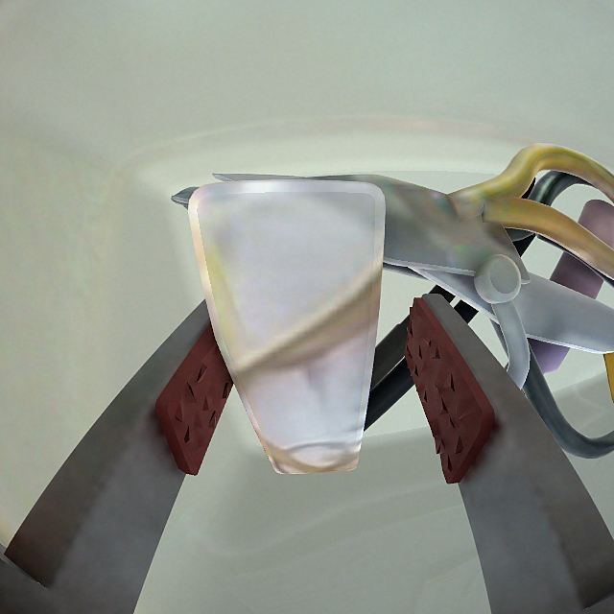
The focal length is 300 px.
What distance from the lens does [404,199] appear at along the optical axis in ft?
0.277

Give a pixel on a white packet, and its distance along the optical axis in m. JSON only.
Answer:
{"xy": [270, 250], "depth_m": 0.046}

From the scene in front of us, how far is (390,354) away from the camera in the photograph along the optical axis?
106 mm

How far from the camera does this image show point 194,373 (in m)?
0.045

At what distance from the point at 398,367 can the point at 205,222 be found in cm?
9.3

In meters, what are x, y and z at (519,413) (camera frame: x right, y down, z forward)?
(0.028, 0.014, 0.031)

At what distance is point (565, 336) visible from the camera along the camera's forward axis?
0.076 metres

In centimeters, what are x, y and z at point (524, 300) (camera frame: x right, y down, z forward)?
(7.0, -0.2, 8.0)

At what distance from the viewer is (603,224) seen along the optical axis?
0.088m

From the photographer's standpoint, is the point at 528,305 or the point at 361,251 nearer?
the point at 361,251

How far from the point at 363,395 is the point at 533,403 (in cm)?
6.5

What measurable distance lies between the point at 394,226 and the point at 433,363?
0.046 meters

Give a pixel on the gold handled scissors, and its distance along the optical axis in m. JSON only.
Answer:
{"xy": [436, 242], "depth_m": 0.082}

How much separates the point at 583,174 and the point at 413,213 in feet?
0.279

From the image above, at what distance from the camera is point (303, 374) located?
6.3 centimetres

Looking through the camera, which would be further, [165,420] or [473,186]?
[473,186]

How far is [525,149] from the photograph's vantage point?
0.079 meters

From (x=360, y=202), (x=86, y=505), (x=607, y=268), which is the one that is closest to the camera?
(x=86, y=505)

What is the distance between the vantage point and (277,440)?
8.0 cm
